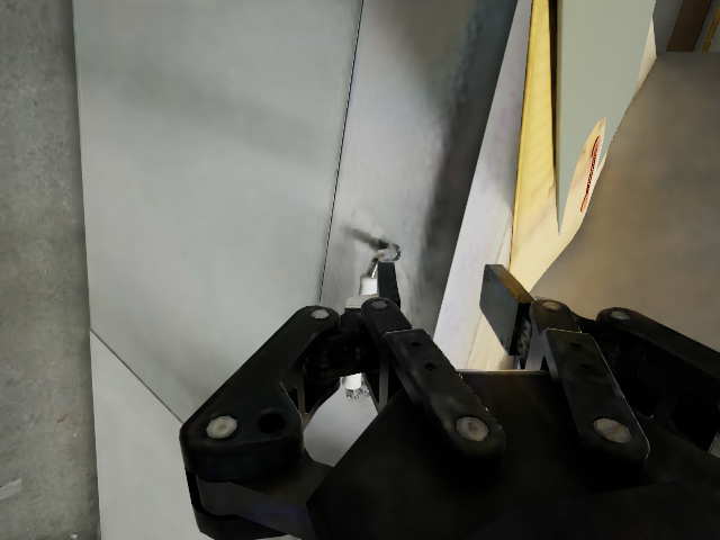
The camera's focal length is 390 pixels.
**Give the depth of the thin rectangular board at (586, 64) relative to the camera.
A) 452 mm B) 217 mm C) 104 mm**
B) 217 mm

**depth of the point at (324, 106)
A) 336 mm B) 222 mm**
A) 336 mm

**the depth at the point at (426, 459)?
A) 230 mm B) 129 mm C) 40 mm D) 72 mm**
D) 72 mm

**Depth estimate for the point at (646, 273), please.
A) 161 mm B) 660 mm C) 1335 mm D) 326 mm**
D) 326 mm

